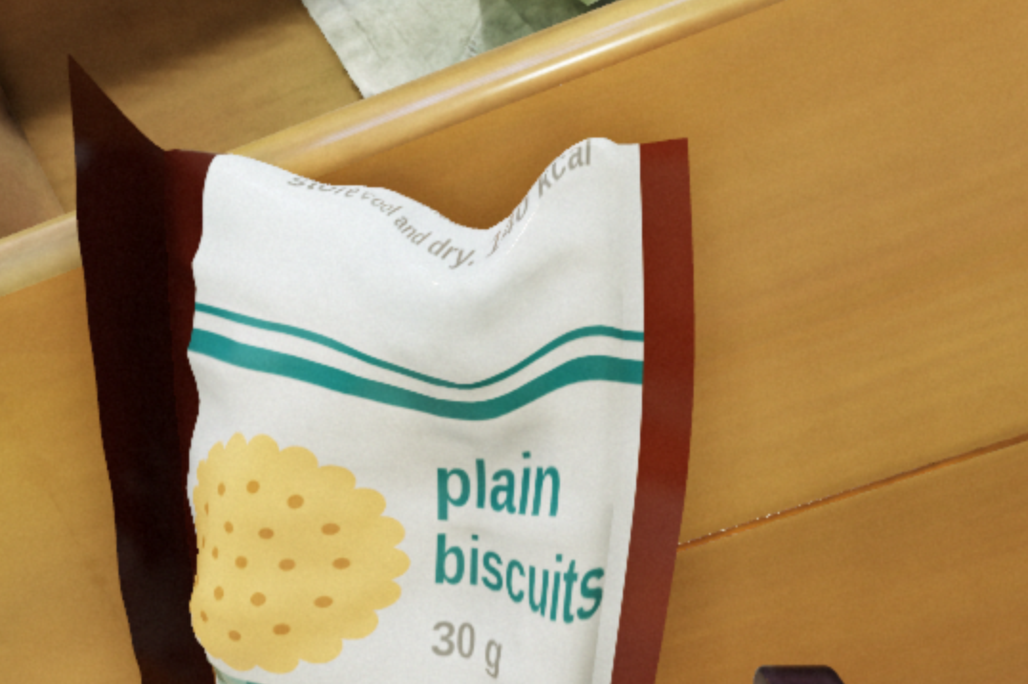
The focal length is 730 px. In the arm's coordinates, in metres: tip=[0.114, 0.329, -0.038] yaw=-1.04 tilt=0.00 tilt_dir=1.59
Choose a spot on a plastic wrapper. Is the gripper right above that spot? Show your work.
Plastic wrapper: pixel (430, 436)
Spot straight below the gripper: (351, 592)
Error right in the picture ~ 0.011 m
Error up in the picture ~ 0.023 m
Picture right, in the arm's axes = (cos(yaw), sin(yaw)) = (cos(-1.04), sin(-1.04)) = (0.506, -0.862)
Picture up, in the arm's axes = (-sin(yaw), cos(yaw)) = (0.862, 0.506)
Move = error right * picture right + error up * picture up = 0.011 * (0.506, -0.862) + 0.023 * (0.862, 0.506) = (0.025, 0.002) m
Goal = tip + move = (0.114, 0.329) + (0.025, 0.002) = (0.139, 0.331) m
Distance to move = sqrt(0.025**2 + 0.002**2) = 0.025 m
Lined up (within 0.02 m)? 0.025 >= 0.02, so no
